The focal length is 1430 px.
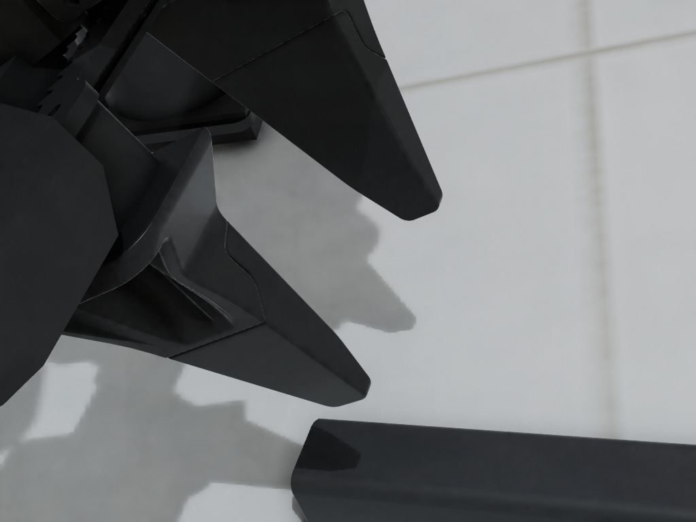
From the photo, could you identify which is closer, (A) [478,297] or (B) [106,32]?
(B) [106,32]

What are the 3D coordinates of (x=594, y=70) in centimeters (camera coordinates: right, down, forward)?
(7.9, -6.1, 46.0)

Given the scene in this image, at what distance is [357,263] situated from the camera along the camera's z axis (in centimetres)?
42.7

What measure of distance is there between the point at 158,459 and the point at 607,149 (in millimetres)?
161

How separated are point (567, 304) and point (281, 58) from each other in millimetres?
126

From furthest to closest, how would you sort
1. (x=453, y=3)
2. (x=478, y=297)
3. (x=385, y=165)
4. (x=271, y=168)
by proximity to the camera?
(x=453, y=3), (x=271, y=168), (x=478, y=297), (x=385, y=165)

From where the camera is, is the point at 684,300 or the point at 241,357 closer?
the point at 241,357

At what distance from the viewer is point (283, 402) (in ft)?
1.30

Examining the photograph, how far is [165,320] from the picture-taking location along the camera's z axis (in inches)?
10.46

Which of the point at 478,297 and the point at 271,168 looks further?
the point at 271,168

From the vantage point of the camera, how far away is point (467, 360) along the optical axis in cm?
38.6

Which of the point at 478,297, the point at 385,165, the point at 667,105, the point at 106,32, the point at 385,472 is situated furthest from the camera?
the point at 667,105

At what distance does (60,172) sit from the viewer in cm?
20.8

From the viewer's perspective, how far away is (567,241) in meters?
0.41

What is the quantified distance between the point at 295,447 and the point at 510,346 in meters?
0.06

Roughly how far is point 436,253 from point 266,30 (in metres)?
0.14

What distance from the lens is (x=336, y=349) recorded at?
27.4cm

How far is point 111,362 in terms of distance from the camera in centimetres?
42.8

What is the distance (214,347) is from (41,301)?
73 millimetres

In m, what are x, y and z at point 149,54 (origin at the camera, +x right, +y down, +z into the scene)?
(-0.065, -0.067, 0.468)

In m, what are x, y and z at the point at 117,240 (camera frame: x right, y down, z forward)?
(-0.036, -0.003, 0.224)

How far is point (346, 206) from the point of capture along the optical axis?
17.64 inches

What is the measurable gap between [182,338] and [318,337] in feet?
0.08
